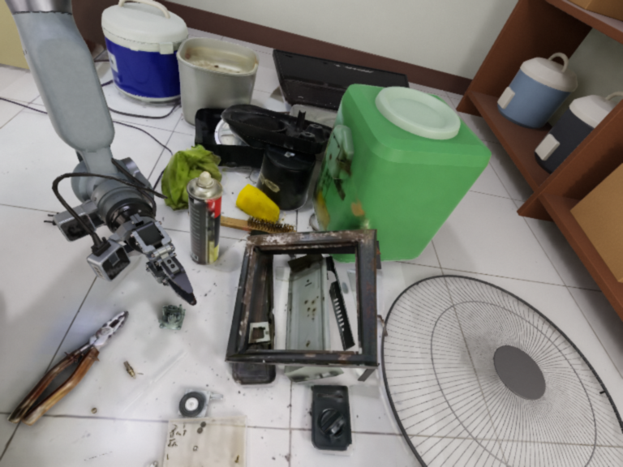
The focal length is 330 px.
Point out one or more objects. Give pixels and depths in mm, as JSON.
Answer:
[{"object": "wire fan guard", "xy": [517, 368], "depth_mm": 671}, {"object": "spray can", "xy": [205, 189], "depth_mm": 616}, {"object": "green container", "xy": [383, 169], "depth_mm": 615}]

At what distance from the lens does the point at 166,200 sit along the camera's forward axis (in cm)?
84.6

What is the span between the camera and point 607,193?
37.39 inches

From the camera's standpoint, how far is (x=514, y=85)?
1.414m

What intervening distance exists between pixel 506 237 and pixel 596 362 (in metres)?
0.404

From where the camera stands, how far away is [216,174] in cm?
87.0

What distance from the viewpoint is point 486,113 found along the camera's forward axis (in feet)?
4.818

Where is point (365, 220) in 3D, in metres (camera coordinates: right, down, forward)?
(0.115, -0.028, 0.709)

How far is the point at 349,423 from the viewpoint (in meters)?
0.587

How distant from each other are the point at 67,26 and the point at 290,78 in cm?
96.7

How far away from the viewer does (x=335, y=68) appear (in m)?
1.505

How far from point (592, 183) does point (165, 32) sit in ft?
4.631

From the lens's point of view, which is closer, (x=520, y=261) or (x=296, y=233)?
(x=296, y=233)

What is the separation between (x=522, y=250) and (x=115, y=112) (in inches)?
53.47

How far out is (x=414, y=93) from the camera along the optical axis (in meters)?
0.733

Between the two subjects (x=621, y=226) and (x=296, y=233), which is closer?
(x=296, y=233)

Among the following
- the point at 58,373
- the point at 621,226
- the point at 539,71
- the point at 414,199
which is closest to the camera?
the point at 58,373

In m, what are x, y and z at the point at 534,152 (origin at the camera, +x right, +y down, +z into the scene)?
(0.842, -0.305, 1.262)
